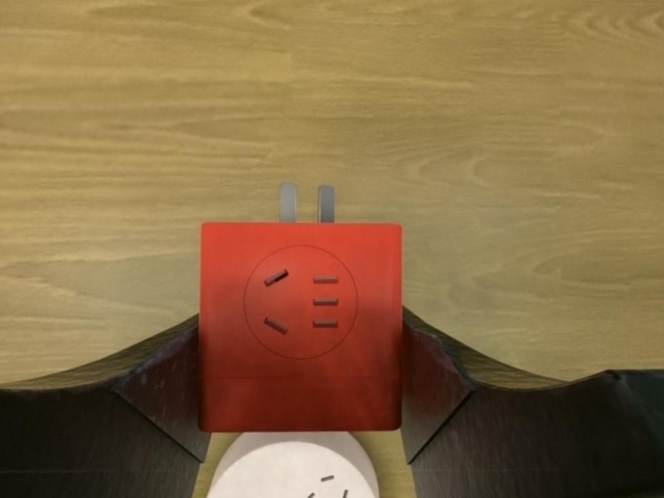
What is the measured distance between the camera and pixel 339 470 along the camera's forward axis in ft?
0.628

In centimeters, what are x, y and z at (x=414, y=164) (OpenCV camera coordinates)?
(5.3, -5.4, 22.6)

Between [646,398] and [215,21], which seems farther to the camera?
[215,21]

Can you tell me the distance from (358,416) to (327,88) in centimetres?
19.6

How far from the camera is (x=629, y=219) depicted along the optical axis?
229 mm

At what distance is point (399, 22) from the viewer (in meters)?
0.228

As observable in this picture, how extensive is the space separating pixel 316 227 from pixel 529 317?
0.614ft

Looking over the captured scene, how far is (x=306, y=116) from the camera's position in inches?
8.85

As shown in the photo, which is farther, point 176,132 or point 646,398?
point 176,132

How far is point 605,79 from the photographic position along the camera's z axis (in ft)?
0.756

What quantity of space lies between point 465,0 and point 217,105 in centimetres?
17.4

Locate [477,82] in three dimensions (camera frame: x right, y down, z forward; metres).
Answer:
(0.094, -0.108, 0.228)

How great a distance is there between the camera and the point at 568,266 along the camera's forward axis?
0.227m

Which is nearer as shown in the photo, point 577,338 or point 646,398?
point 646,398

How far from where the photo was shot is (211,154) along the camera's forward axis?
22.3 centimetres

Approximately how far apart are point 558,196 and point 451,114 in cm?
8.8

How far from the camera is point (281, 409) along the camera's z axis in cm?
10.0

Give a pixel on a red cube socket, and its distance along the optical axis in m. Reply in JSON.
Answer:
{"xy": [327, 347], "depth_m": 0.101}
